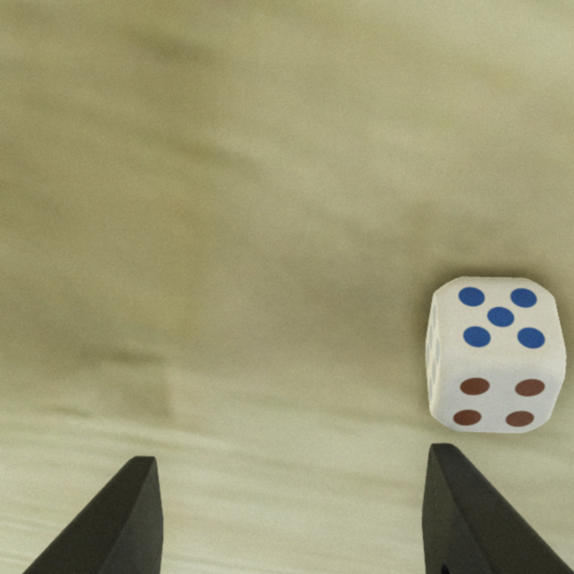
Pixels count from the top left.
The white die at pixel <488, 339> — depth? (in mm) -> 94 mm
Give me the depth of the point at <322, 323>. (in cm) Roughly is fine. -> 11 cm
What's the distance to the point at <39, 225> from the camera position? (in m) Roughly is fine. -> 0.10 m
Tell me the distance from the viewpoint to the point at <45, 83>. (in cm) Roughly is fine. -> 9 cm
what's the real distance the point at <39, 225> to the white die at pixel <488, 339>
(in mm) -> 52 mm
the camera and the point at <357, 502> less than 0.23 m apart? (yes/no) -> yes
